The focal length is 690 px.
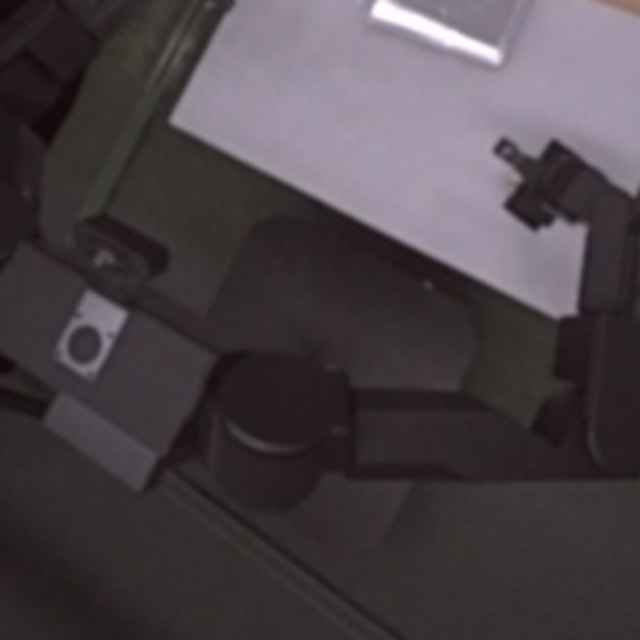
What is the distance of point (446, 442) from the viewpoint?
2.395 ft

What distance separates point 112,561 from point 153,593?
0.142m

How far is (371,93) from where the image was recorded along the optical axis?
1163mm

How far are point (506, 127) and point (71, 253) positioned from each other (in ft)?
2.297

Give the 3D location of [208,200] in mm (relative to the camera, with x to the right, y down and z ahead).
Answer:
(-315, -357, 1976)

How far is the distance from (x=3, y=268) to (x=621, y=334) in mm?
677

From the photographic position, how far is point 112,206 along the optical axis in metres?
2.065

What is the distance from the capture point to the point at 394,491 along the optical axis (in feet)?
5.150

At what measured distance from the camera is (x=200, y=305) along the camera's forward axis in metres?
1.980

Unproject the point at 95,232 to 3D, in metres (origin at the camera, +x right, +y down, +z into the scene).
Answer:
(-0.214, -0.091, 0.679)

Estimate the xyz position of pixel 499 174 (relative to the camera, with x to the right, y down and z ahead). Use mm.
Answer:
(297, -245, 1100)

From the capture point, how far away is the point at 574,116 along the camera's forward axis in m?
1.064

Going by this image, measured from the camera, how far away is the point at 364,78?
45.91 inches

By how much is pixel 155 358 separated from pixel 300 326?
3.050 ft

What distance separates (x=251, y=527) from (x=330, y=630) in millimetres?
310

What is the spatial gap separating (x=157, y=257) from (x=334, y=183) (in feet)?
1.857

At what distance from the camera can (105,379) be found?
2.389 feet

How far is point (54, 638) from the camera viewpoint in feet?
6.867
